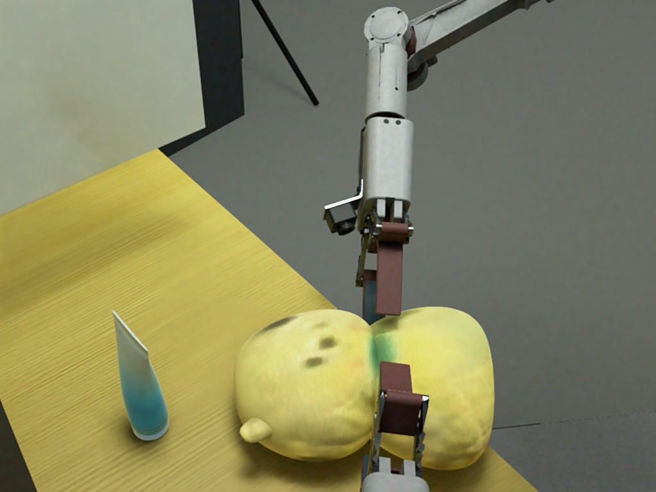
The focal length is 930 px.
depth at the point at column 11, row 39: 71.5 cm
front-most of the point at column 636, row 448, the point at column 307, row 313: The point at column 307, row 313
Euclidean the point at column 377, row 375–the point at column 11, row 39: 38.9 cm
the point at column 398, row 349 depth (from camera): 76.8 cm
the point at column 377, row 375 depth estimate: 75.5 cm
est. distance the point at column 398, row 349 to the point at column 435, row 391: 4.9 cm
